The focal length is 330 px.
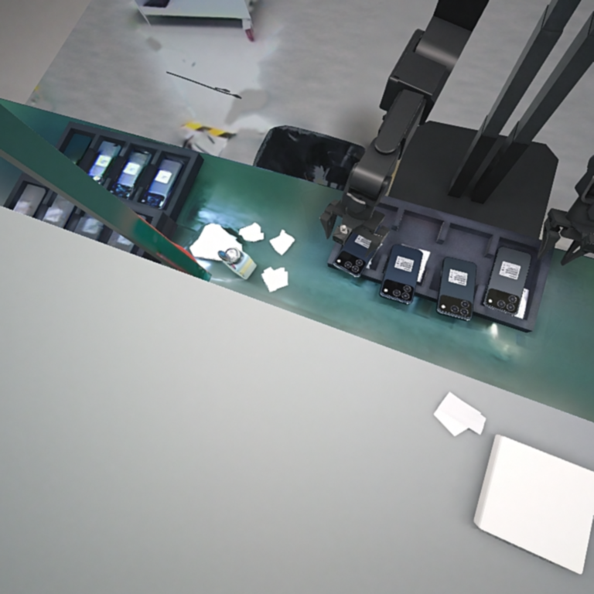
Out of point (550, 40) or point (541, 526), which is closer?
point (541, 526)

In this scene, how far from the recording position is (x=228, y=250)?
0.80 m

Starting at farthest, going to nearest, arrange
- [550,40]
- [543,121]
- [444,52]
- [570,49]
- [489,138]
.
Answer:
[489,138] → [543,121] → [570,49] → [550,40] → [444,52]

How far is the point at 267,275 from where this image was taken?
2.881 feet

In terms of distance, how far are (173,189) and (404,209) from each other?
662 mm

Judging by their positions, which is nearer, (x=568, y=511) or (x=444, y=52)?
(x=568, y=511)

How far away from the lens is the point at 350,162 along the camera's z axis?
125.9 cm

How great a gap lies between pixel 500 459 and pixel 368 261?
52.6 cm

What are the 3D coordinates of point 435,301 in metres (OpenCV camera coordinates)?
(0.333, 0.010, 0.793)

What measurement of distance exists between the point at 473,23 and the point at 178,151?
0.78m

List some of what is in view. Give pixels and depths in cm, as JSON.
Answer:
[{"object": "blue-grey smartphone", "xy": [396, 268], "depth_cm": 80.4}, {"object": "tray", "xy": [142, 145], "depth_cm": 101.3}]

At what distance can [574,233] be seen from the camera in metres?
0.66

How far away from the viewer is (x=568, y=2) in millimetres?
677

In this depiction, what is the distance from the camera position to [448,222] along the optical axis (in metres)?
0.82

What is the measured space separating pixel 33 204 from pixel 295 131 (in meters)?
0.90

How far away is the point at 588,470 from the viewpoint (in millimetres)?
351

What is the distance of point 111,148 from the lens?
1044 mm

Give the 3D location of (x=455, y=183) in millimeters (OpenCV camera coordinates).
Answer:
(624, -445, 1298)
